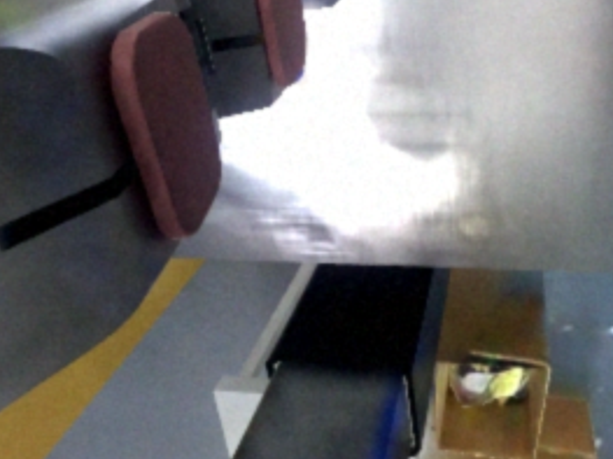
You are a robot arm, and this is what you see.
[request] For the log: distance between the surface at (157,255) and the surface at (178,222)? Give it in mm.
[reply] Close to 5 millimetres.
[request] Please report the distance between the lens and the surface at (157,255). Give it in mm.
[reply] 76 millimetres, roughly.
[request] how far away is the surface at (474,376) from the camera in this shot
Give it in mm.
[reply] About 1270 millimetres.
